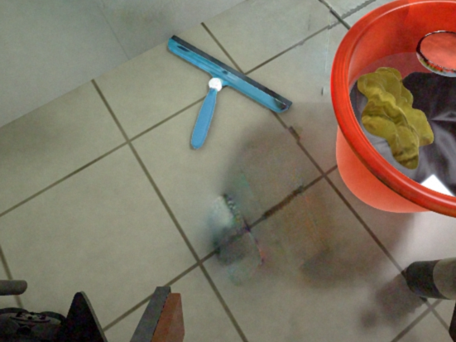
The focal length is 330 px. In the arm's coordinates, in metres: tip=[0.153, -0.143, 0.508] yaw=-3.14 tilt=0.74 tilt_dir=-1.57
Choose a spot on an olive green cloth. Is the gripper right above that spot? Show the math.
Olive green cloth: pixel (406, 125)
Going straight down, the gripper lands at: (273, 288)
Error right in the image ≈ 0.190 m
Error up in the image ≈ 0.220 m
Image right, in the arm's axes = (cos(yaw), sin(yaw)) = (cos(-3.14), sin(-3.14)) = (-1.000, -0.002)
Image up, in the arm's axes = (-sin(yaw), cos(yaw)) = (0.002, -1.000)
Move = error right * image right + error up * image up = 0.190 * (-1.000, -0.002) + 0.220 * (0.002, -1.000) = (-0.190, -0.220) m
Goal = tip + move = (0.153, -0.143) + (-0.190, -0.220) = (-0.037, -0.363) m
Distance to move = sqrt((-0.190)^2 + (-0.220)^2) = 0.291 m
Lined up (within 0.02 m)? 0.291 >= 0.02, so no
